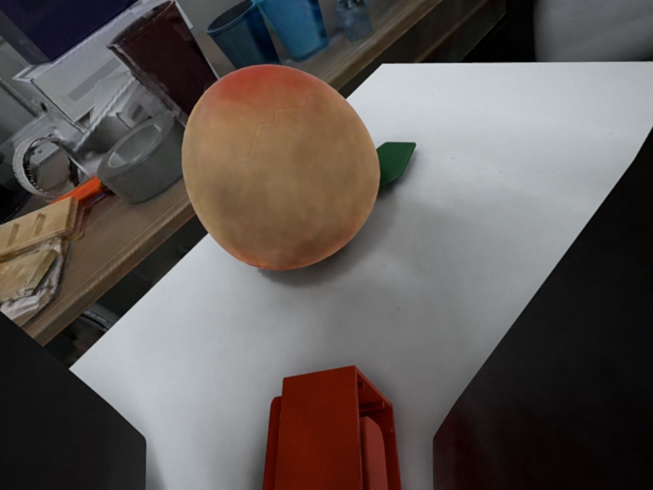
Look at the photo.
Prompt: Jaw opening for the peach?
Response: ~2.6 inches

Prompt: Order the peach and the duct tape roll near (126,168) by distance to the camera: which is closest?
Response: the peach

